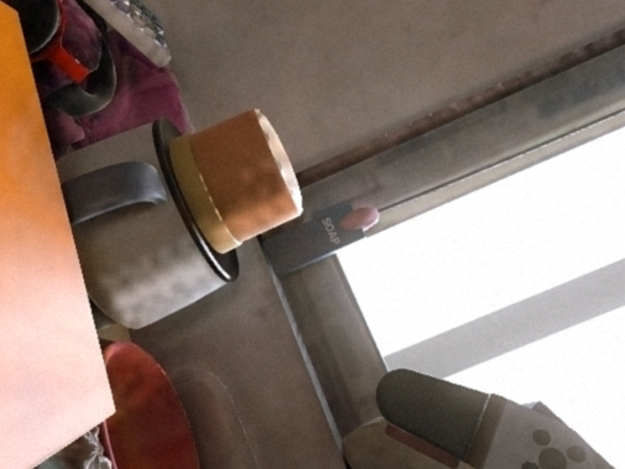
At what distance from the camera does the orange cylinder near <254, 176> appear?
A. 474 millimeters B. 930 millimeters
A. 474 millimeters
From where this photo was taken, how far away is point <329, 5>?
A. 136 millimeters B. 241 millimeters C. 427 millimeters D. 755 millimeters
D. 755 millimeters
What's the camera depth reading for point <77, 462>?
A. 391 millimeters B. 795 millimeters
A. 391 millimeters
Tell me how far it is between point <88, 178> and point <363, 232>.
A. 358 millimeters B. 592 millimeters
A. 358 millimeters
